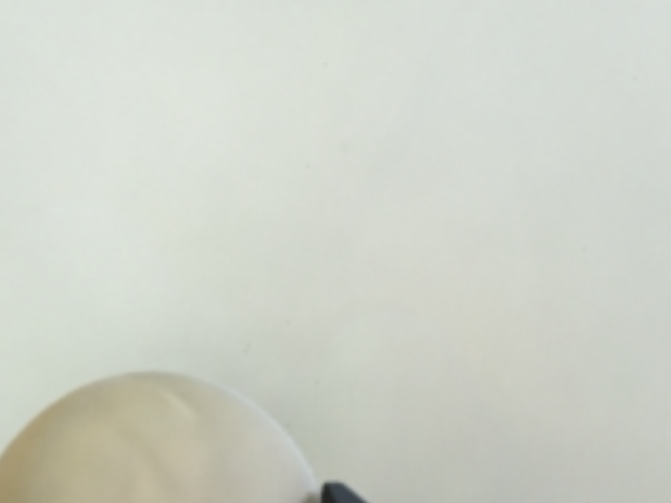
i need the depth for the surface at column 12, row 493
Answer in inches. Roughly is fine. 4 in from the camera.
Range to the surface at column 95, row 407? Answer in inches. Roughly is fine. Somewhere near 4 in.
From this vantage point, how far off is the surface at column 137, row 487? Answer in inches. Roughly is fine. Looks like 4 in.
